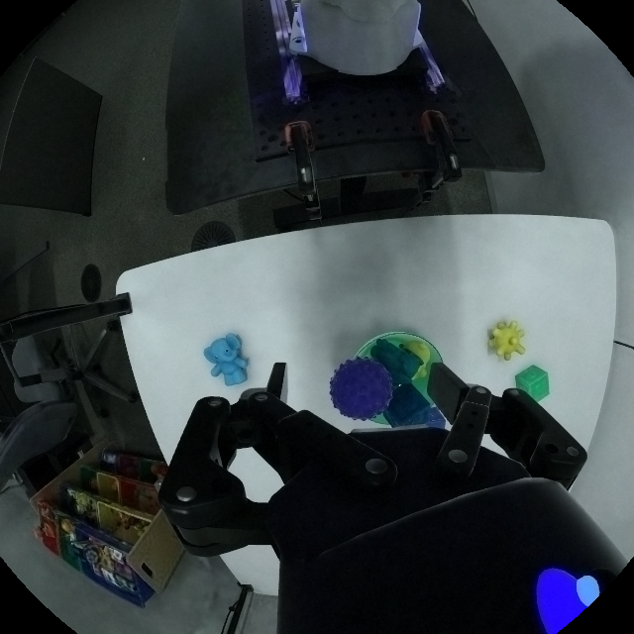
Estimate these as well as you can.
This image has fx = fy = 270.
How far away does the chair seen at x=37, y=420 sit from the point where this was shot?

67.5 centimetres

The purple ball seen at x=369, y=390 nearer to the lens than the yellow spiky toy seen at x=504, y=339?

yes

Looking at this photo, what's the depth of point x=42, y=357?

81.6 centimetres

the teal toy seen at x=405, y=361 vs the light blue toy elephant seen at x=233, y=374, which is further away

the light blue toy elephant

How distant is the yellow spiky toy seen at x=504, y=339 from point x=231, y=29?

75.1 centimetres

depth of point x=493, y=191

93.0 centimetres

